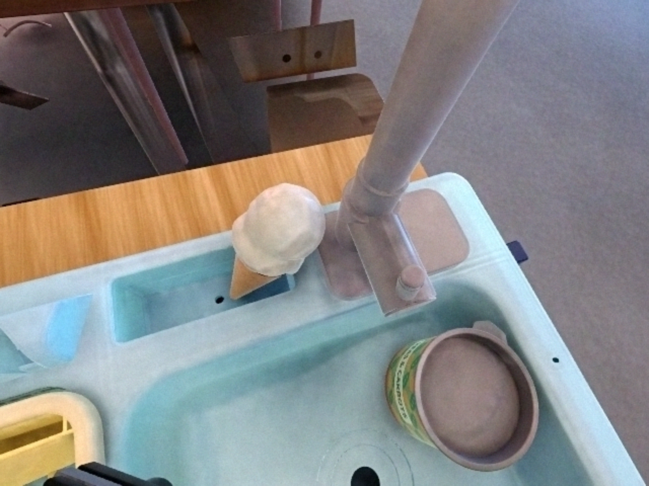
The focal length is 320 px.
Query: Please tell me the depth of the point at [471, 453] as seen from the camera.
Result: 16.1 cm
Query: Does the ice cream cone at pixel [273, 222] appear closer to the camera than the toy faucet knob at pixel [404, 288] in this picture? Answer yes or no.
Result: No
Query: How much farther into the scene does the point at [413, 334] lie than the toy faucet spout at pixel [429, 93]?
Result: 14.8 cm
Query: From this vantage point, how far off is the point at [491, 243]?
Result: 20.2 cm
